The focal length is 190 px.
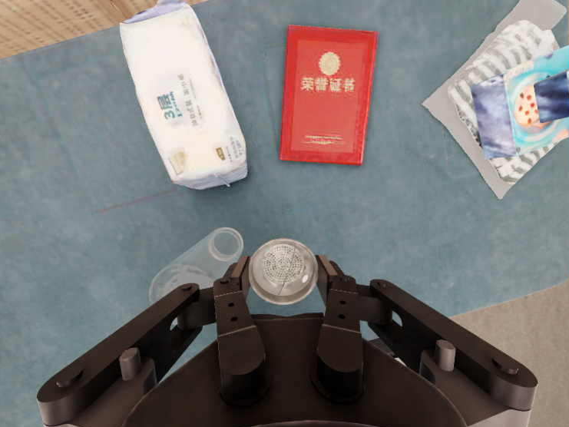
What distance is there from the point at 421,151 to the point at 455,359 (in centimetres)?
41.1

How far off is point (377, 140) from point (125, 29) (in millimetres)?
404

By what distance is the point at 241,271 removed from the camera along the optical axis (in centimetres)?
12.1

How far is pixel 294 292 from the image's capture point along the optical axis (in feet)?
0.500

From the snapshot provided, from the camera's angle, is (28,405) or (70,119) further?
(28,405)

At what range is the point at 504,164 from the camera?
0.377 metres

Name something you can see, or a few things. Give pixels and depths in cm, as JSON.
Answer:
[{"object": "red certificate booklet", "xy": [335, 68], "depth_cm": 33.7}, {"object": "small metal strainer", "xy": [270, 279], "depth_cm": 15.6}, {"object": "blue cookie box", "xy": [509, 135], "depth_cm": 32.3}, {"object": "white tissue pack", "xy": [171, 64], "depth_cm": 24.5}]

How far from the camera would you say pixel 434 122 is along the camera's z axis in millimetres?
372

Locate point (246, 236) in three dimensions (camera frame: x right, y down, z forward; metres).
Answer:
(-0.075, 0.047, 0.379)

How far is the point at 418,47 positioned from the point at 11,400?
1.067m

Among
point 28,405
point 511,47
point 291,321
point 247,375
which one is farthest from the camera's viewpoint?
point 28,405

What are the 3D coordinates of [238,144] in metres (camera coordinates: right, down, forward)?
(-0.065, -0.095, 0.270)

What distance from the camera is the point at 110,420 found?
4.9 centimetres

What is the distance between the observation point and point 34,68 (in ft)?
1.046

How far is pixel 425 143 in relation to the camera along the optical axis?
376 millimetres

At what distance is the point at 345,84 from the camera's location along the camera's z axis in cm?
34.2

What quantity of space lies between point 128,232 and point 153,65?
28.5cm

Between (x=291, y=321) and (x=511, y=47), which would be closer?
(x=291, y=321)
